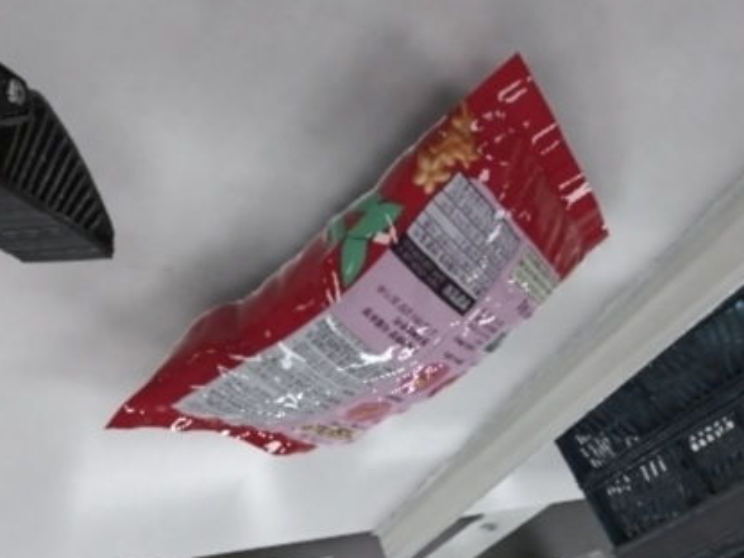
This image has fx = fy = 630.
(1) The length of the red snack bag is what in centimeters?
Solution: 22.8 centimeters
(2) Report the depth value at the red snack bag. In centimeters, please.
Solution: 26.6 centimeters
